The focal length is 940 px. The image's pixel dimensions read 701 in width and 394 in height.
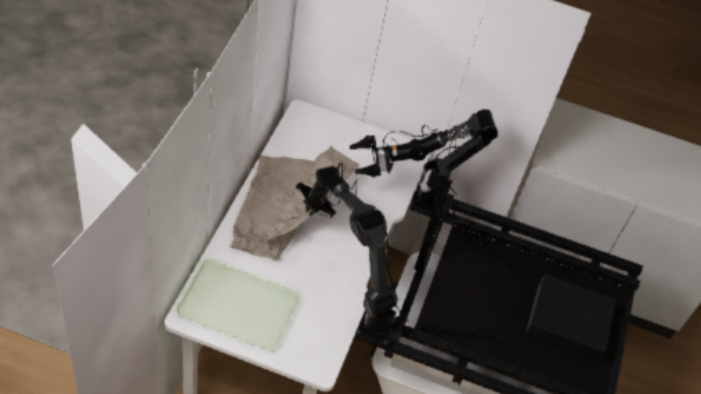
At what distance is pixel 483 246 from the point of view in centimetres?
344.2

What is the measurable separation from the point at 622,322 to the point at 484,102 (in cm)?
93.6

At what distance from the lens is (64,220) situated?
413.5 centimetres

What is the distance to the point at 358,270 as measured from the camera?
3.32 m

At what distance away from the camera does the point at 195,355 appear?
329.3 centimetres

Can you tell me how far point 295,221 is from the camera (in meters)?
3.22

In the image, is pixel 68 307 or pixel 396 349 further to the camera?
pixel 396 349

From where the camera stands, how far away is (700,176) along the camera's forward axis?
12.528 feet

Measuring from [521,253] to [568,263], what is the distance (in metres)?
0.17

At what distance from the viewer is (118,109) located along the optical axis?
4.60m

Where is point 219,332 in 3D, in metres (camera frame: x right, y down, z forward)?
(-0.431, 0.445, 3.080)

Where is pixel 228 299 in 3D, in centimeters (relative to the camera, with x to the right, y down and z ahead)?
(-41.0, 34.5, 316.4)

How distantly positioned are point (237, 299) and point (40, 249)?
1.28 metres

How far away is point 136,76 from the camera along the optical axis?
187.56 inches

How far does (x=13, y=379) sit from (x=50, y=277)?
0.49 meters

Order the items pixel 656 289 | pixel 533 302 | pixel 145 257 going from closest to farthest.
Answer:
pixel 145 257, pixel 533 302, pixel 656 289

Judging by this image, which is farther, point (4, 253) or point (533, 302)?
point (4, 253)

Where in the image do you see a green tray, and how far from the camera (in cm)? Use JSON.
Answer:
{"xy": [221, 285], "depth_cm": 319.5}
